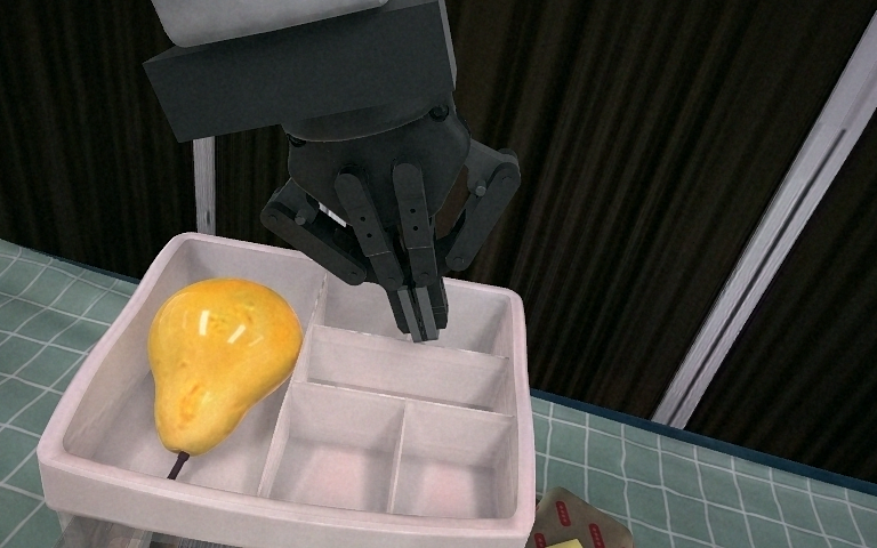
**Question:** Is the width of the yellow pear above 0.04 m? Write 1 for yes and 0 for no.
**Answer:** 1

